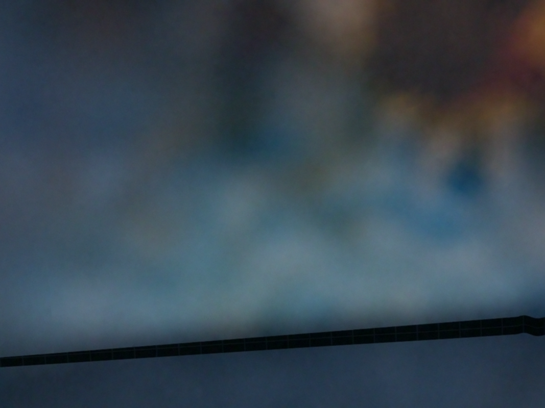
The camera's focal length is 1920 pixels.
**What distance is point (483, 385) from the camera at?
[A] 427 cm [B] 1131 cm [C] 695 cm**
A

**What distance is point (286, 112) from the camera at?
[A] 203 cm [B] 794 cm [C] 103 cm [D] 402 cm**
D

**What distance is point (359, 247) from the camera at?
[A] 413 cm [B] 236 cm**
A

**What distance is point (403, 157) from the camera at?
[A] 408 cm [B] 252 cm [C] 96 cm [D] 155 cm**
A

